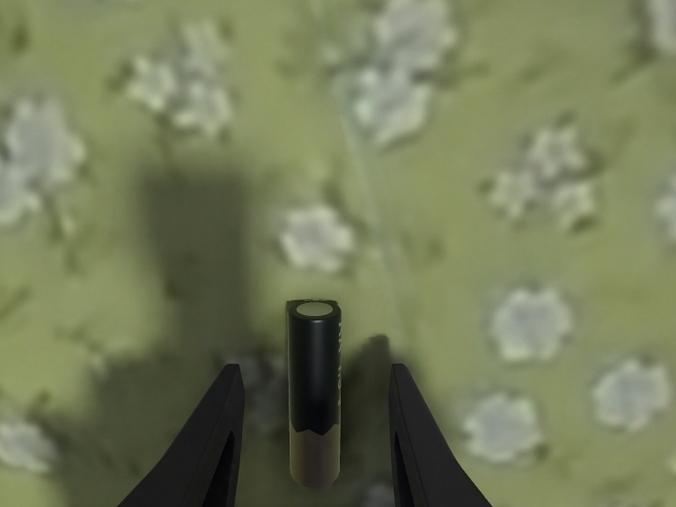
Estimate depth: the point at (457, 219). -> 13.1 cm.
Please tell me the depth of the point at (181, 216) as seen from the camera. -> 12.9 cm.
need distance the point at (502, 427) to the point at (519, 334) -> 2.9 cm.
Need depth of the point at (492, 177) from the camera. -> 12.8 cm.
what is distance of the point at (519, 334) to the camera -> 13.9 cm.
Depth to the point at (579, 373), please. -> 14.2 cm.
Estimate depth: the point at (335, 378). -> 13.0 cm.
